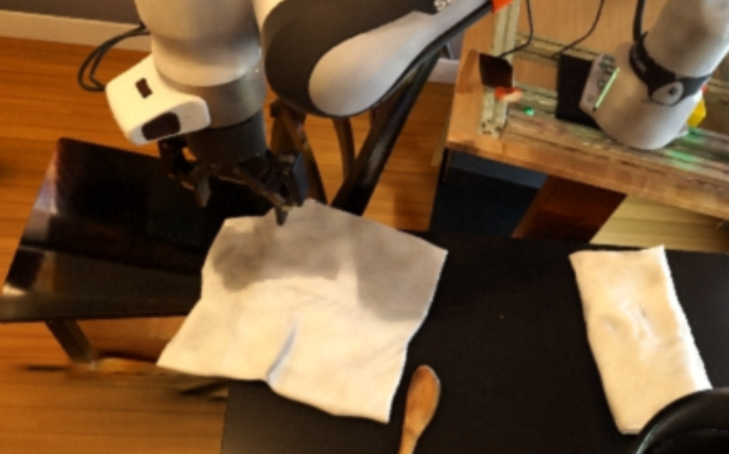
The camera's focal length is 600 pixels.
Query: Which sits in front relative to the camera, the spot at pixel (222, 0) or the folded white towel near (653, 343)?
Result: the spot at pixel (222, 0)
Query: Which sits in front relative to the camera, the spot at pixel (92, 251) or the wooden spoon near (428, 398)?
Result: the wooden spoon near (428, 398)
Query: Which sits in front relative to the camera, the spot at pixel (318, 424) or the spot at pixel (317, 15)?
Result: the spot at pixel (317, 15)
